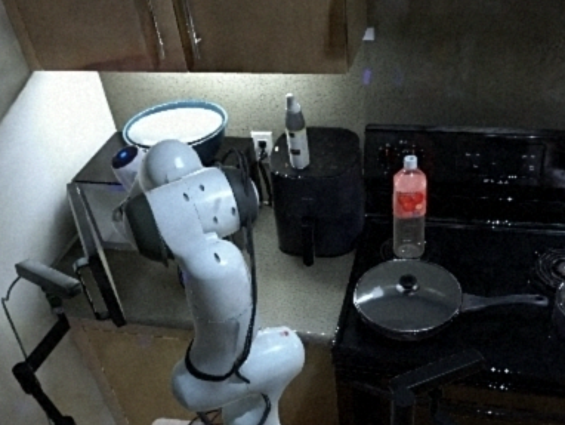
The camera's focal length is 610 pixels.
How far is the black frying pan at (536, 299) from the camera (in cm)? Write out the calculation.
Real size ≈ 19.1 cm
Opposite edges: (463, 303), (545, 296)
Size in pixels = √((545 − 463)² + (303 − 296)²) = 82 px
Distance = focal length × real size ÷ size in pixels = 610 × 19.1 ÷ 82 = 142.1 cm
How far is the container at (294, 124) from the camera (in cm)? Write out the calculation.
Real size ≈ 21.1 cm
Opposite edges: (291, 94), (300, 168)
Size in pixels = √((300 − 291)² + (168 − 94)²) = 75 px
Distance = focal length × real size ÷ size in pixels = 610 × 21.1 ÷ 75 = 171.6 cm
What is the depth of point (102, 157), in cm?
187.7
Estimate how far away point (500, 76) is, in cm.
166.1
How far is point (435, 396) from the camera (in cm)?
106.5
